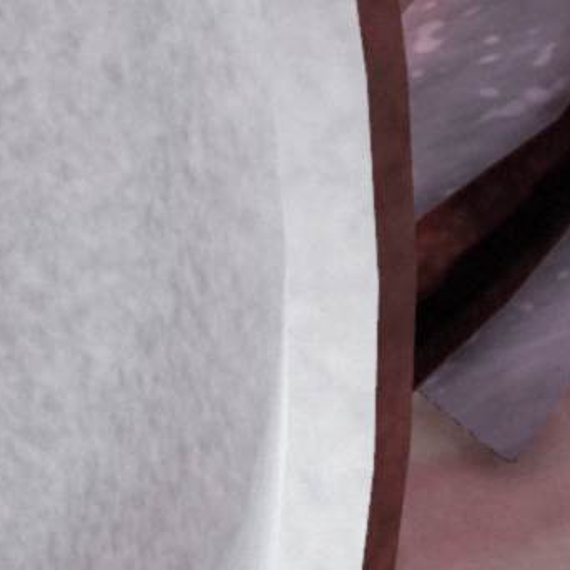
point <200, 306> range from camera:
162 millimetres.
point <117, 354> range from camera:
183 millimetres.
point <283, 58> range from camera:
91 millimetres.
point <196, 103> range from camera:
156 millimetres.
point <476, 539> range from camera:
310 millimetres.
point <185, 210> range from camera:
163 millimetres.
est. distance point <476, 539> to point <185, 210>:
171 millimetres.
point <321, 102> depth from viewpoint:
90 millimetres.
